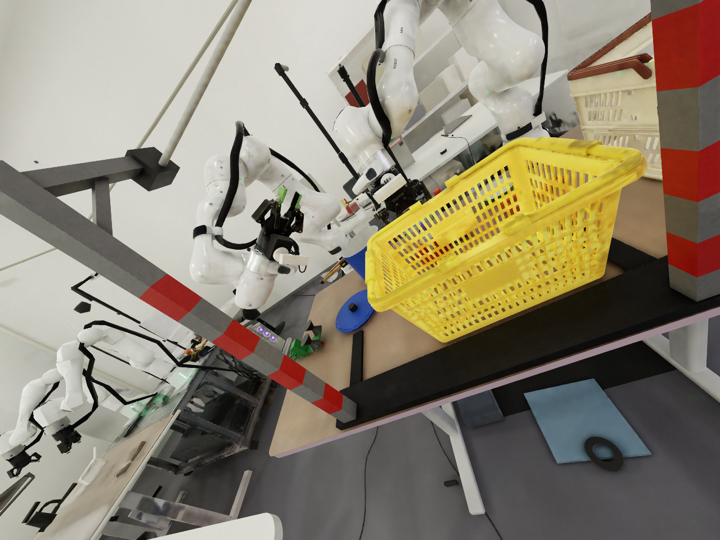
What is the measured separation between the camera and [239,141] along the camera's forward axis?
0.640m

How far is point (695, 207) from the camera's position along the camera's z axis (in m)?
0.203

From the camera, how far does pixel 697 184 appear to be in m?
0.192

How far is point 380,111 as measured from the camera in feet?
1.551

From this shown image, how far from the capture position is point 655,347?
853 mm

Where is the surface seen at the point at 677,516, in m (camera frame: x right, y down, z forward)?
(0.882, 0.685, 0.634)

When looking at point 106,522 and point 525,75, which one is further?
point 106,522

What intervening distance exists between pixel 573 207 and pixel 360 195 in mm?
1847

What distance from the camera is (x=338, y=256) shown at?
106.0 centimetres

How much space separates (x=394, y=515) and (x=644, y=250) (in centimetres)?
135.1

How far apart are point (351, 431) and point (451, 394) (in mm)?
217

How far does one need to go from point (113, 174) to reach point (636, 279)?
71.8 cm

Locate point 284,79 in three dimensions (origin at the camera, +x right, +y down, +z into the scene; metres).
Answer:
(-0.352, -0.896, 1.071)

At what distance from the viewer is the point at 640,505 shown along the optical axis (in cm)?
67.8

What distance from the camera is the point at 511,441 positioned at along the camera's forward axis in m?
0.952

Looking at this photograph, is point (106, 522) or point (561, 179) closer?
point (561, 179)

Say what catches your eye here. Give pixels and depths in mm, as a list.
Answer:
- saucepan lid [354, 309]: 695 mm
- yellow shopping basket [599, 158]: 275 mm
- green wheeled toy [302, 347]: 721 mm
- light blue rectangular slab [565, 422]: 877 mm
